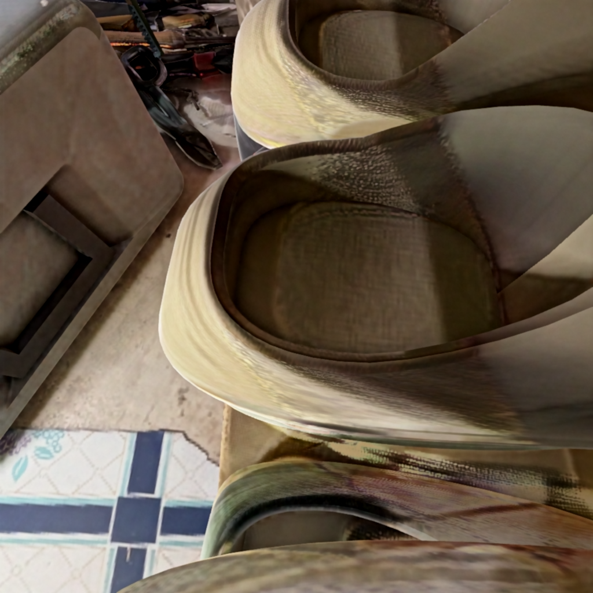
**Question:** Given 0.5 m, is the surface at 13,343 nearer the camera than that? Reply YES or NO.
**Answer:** YES.

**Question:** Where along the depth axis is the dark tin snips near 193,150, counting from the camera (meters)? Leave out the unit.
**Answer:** 0.397

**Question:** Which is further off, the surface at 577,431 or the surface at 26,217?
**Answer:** surface at 26,217

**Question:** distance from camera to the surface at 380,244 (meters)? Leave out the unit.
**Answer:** 0.120

